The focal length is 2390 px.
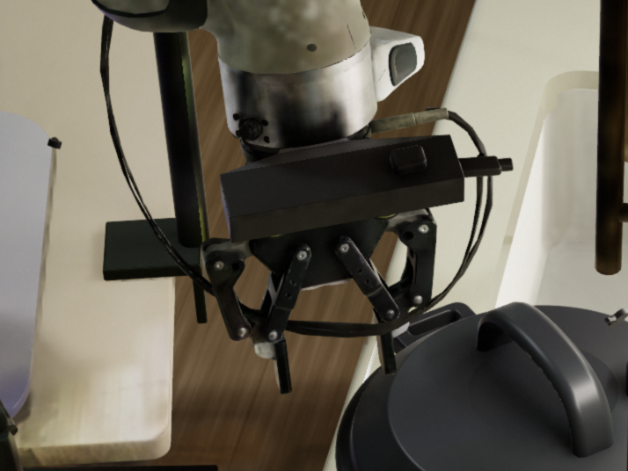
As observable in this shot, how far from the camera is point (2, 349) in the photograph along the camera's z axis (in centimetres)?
197.9

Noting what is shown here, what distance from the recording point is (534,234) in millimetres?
2389

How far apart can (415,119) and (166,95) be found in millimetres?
606

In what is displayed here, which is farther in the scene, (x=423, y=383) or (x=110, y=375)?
(x=110, y=375)

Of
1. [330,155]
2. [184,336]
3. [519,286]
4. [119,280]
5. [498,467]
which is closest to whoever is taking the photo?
[330,155]

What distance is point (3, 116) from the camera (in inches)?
88.77

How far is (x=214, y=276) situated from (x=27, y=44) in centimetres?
101.1

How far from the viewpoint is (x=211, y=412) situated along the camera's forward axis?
328.4cm

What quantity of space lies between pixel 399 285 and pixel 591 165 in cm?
100.6

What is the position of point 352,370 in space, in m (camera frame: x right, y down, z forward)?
(0.054, 0.189, 3.339)

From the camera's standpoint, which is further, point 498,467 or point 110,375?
point 110,375

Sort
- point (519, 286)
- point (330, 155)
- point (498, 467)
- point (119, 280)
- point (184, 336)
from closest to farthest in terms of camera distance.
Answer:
point (330, 155)
point (498, 467)
point (119, 280)
point (519, 286)
point (184, 336)

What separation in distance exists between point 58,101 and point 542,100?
0.470 meters

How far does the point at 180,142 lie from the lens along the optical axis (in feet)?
6.567

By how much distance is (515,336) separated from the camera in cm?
157.3

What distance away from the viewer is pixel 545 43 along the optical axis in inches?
94.66

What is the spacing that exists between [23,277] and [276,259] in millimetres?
679

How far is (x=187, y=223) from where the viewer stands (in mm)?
2055

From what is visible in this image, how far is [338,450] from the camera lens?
1.628 m

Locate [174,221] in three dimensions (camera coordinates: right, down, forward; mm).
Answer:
(-123, -13, 2104)

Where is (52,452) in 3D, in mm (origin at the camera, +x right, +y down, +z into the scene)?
(-209, 173, 1897)

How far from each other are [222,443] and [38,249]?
1184 millimetres

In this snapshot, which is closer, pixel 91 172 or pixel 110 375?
pixel 110 375
